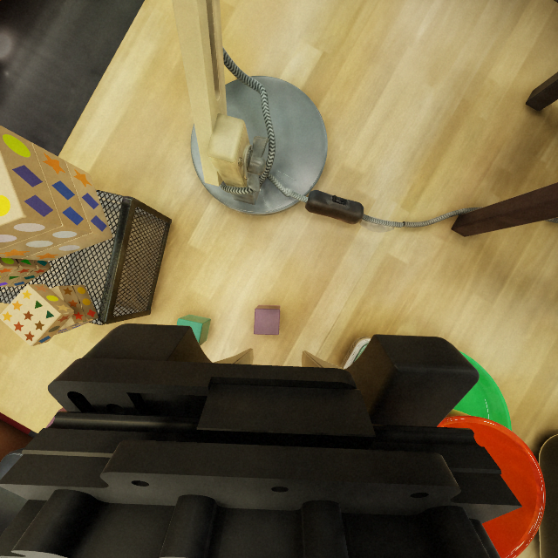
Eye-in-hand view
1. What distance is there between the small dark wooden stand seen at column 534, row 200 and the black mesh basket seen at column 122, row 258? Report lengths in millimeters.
329
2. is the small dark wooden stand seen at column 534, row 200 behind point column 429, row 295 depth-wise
no
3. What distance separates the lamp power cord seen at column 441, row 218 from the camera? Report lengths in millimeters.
211
